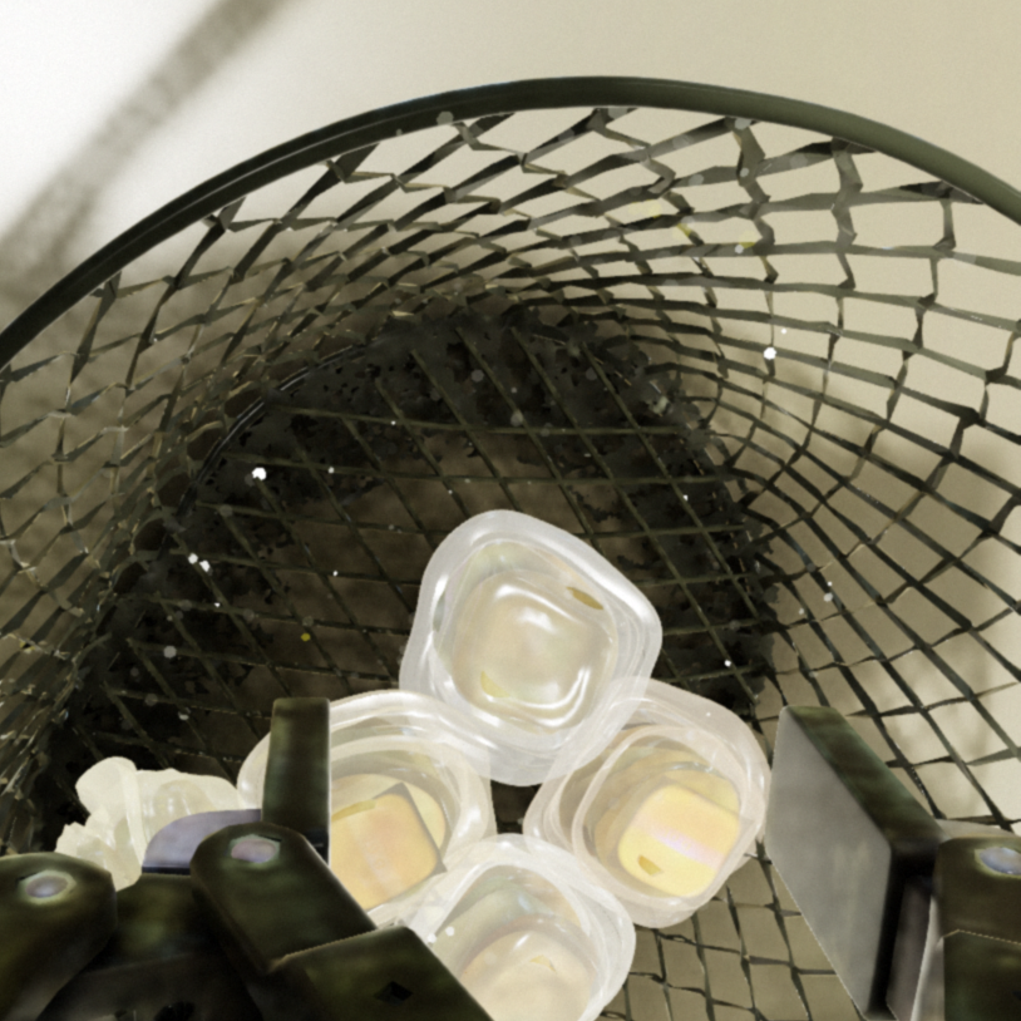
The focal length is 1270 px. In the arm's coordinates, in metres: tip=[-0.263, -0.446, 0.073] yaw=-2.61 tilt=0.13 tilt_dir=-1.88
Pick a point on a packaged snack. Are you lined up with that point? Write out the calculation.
Packaged snack: at (519, 699)
Going straight down, the gripper lands at: (491, 678)
Offset right in the picture ≈ 0.004 m
Offset up in the picture ≈ -0.003 m
Picture right, in the arm's axes = (cos(yaw), sin(yaw)) = (cos(-2.61), sin(-2.61)) = (-0.862, -0.507)
Picture up, in the arm's axes = (-sin(yaw), cos(yaw)) = (0.507, -0.862)
Move = offset right * picture right + offset up * picture up = 0.004 * (-0.862, -0.507) + (-0.003) * (0.507, -0.862) = (-0.005, 0.001) m
Target = tip + move = (-0.263, -0.446) + (-0.005, 0.001) = (-0.268, -0.445) m
Length of the move = sqrt((-0.005)^2 + 0.001^2) = 0.005 m
Lined up (within 0.02 m)? 0.005 < 0.02, so yes
